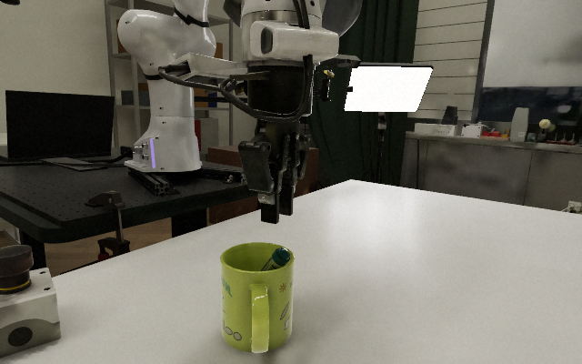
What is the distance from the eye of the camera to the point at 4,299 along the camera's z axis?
14.62 inches

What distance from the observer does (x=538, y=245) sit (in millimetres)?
741

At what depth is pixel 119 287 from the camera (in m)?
0.516

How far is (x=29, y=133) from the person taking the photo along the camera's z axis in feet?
4.006

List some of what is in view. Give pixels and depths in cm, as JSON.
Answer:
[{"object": "green cup", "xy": [244, 286], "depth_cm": 37.0}]

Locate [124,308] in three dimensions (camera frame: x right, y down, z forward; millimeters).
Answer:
(-219, 165, 464)

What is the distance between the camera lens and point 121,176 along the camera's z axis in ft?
3.290

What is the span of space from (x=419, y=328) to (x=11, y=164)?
4.286 feet

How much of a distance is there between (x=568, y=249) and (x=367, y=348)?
1.899 ft

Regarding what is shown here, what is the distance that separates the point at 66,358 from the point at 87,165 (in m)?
0.862

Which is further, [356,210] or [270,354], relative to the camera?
[356,210]

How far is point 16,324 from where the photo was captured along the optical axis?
0.370 metres

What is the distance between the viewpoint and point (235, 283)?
374 millimetres

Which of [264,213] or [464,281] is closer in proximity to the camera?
[264,213]

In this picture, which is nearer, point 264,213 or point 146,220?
point 264,213

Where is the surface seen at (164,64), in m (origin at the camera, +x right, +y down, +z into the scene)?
(-0.306, -0.284, 0.851)

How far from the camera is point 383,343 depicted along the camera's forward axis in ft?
1.346

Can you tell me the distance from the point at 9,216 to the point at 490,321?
2.835 feet
